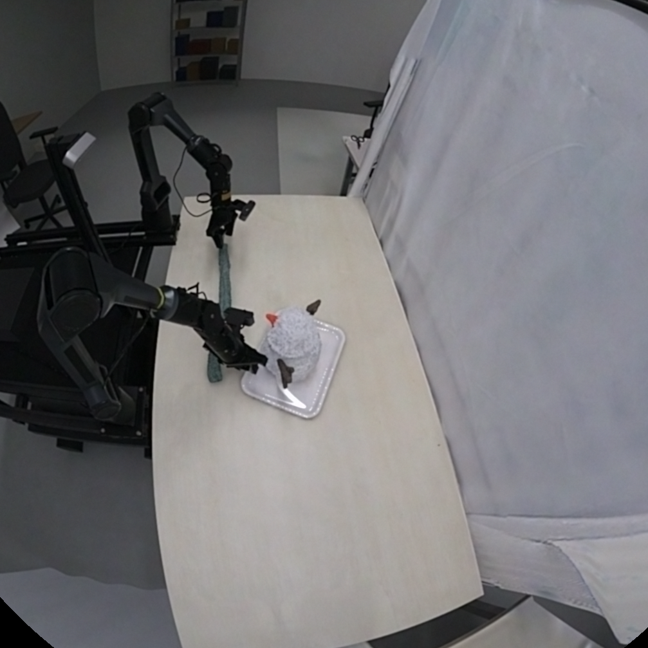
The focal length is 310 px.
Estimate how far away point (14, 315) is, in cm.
55.7
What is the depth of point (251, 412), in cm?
67.5
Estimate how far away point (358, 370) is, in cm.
79.7
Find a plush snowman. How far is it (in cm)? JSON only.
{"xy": [298, 337], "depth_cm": 61.7}
